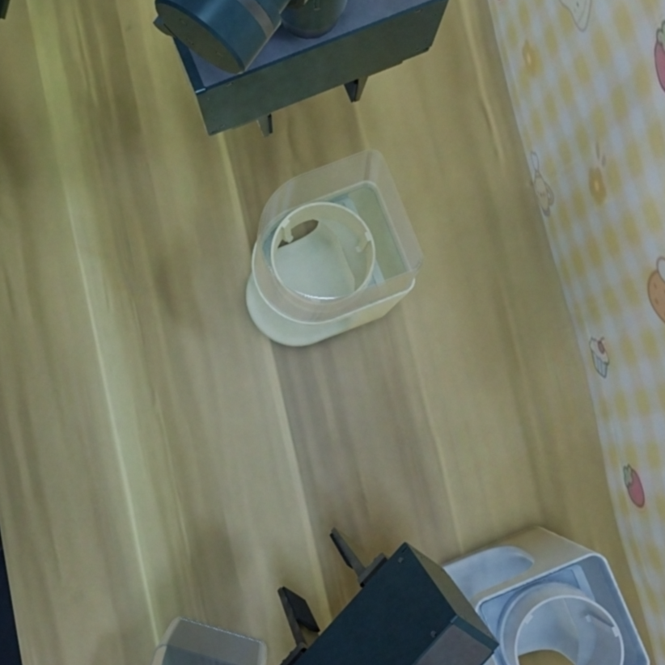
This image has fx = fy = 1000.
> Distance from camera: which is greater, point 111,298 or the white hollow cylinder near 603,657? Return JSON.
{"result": "point 111,298"}
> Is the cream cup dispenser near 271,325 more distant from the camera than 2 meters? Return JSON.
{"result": false}
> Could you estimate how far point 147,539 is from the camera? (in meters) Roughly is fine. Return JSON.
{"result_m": 0.98}
